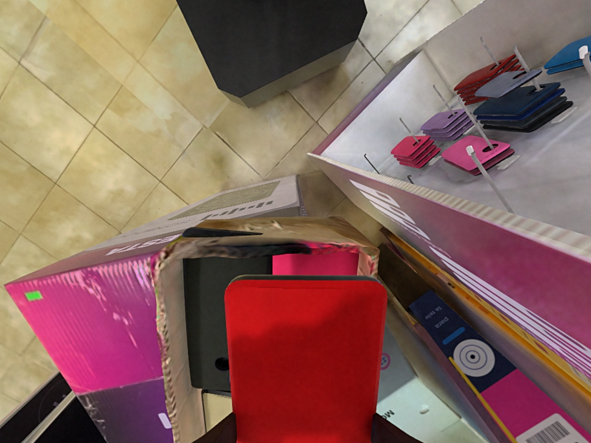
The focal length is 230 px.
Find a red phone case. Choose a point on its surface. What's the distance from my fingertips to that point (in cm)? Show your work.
Where the fingertips would meet: pixel (303, 422), depth: about 13.0 cm
Red phone case: pixel (285, 377), depth: about 11.6 cm
Ahead = object depth - fingertip depth = 11.6 - 13.0 = -1.4 cm
Right of the fingertips: about -0.9 cm
Down from the fingertips: about -3.4 cm
Distance = sqrt(ahead^2 + right^2 + down^2) = sqrt((-1.4)^2 + (-0.9)^2 + (-3.4)^2) = 3.8 cm
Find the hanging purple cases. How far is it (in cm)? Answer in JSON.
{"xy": [442, 118], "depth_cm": 70.5}
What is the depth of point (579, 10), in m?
0.492
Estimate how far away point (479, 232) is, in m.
0.194
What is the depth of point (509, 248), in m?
0.172
